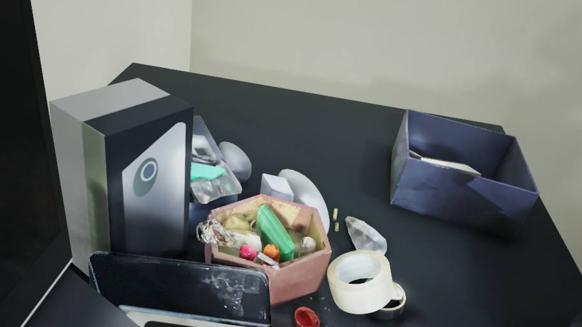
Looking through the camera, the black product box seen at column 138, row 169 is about 43 cm away.
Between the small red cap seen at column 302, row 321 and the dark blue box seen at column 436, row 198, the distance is 25 cm.
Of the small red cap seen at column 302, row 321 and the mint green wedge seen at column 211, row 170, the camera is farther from the mint green wedge.
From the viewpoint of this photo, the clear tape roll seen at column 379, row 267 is 50 cm away.
